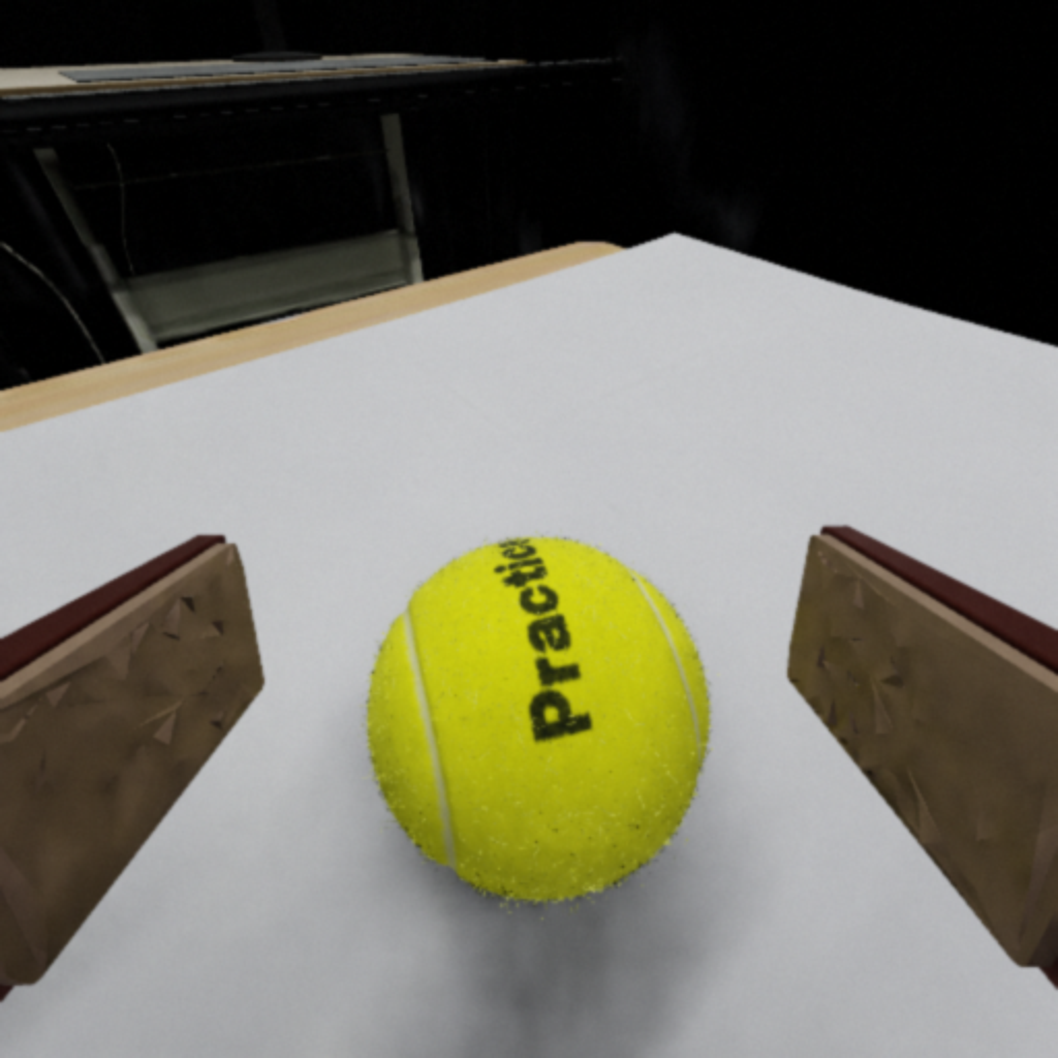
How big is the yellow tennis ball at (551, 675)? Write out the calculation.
Actual span: about 5.8 cm
Edge pixels: (479, 894), (596, 543)
Apparent span = sqrt((596 - 479)^2 + (894 - 543)^2) = 370 px
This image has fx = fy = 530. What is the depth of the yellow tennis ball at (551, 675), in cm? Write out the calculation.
Distance = focal length * actual span / apparent span = 530 * 5.8 / 370 = 8.3 cm
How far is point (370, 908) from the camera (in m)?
0.11
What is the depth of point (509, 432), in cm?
23.9
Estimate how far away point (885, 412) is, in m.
0.25
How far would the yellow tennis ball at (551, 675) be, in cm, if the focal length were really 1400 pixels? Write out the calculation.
Distance = focal length * actual span / apparent span = 1400 * 5.8 / 370 = 21.9 cm
